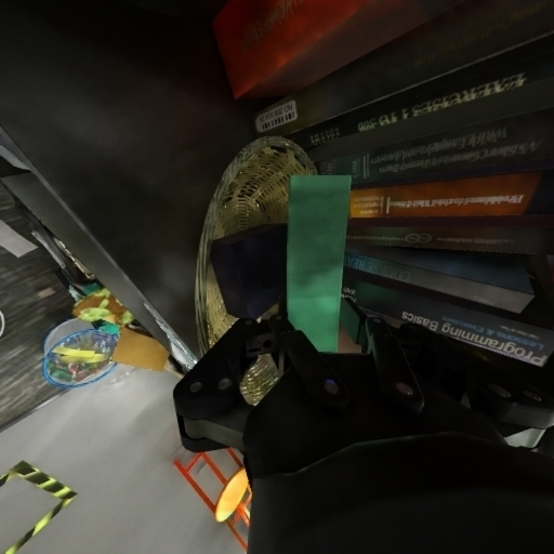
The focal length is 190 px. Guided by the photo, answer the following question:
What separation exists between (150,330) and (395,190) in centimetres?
58.5

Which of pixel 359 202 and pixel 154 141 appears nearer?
pixel 154 141

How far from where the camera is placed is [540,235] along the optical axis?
0.426 feet

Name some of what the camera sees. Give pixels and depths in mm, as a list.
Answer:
- dark book (398, 73): 116 mm
- green block (311, 285): 127 mm
- brown cardboard (143, 352): 699 mm
- wicker basket (215, 317): 184 mm
- black book (504, 82): 100 mm

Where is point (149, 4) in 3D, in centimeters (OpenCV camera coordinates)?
(-8.1, -17.3, 12.0)

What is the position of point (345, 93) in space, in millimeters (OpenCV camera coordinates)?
(49, -132, 135)

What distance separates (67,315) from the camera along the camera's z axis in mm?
1127

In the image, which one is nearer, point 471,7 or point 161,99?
point 471,7

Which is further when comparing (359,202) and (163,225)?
(359,202)

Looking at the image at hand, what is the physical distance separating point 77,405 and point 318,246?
1.893 meters

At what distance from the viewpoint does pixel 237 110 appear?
0.175 metres

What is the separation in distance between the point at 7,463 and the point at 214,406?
197.4 cm

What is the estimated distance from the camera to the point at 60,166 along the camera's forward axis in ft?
0.329

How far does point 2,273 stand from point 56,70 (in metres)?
1.518

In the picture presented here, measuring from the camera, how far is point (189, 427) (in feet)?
0.221

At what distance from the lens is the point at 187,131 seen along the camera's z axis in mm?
145

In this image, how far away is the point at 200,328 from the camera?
0.105 m

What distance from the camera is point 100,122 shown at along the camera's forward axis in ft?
0.359
